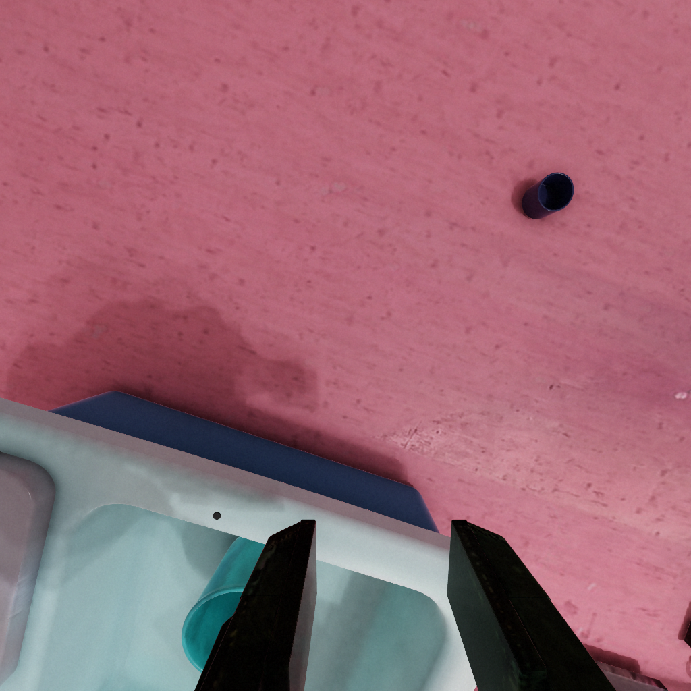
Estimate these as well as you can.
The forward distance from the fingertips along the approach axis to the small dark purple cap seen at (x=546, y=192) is 0.106 meters.
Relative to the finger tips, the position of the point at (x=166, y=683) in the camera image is lower.
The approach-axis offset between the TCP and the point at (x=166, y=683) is 0.088 meters.
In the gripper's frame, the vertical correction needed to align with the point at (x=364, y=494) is 0.041 meters down.
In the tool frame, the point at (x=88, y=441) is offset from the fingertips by 0.118 meters to the left, 0.022 meters up and 0.029 meters forward.
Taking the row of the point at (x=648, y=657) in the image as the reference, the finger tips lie above it.
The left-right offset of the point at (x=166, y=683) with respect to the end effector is 0.149 meters to the left.
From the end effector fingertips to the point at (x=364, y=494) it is 0.089 meters.
